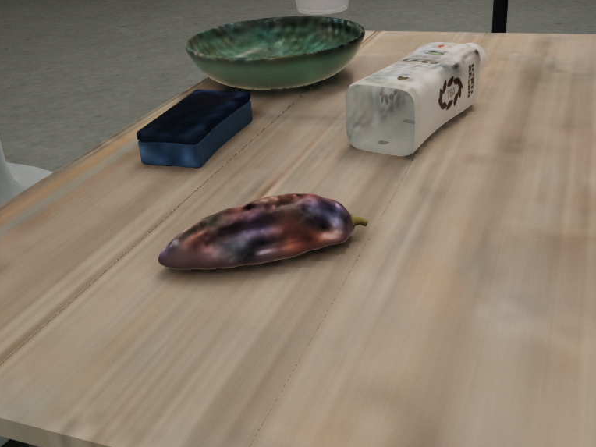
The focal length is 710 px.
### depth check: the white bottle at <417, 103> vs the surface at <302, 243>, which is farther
Depth comparison of the white bottle at <417, 103> and the surface at <302, 243>: the farther is the white bottle at <417, 103>.

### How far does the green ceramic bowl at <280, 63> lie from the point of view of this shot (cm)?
The scene depth at the green ceramic bowl at <280, 63> is 73.1 cm.

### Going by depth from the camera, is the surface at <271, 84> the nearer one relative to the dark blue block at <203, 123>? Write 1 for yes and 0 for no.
0

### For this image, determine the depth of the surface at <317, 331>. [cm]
The picture puts the surface at <317, 331> at a depth of 39.0 cm.

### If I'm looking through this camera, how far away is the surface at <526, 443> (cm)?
Looking through the camera, the surface at <526, 443> is about 30.7 cm away.

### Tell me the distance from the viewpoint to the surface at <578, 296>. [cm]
The surface at <578, 296> has a depth from the camera of 40.1 cm.

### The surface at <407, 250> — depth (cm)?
Seen from the camera, the surface at <407, 250> lies at a depth of 46.0 cm.

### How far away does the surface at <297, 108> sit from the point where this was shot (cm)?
The picture puts the surface at <297, 108> at a depth of 73.4 cm.

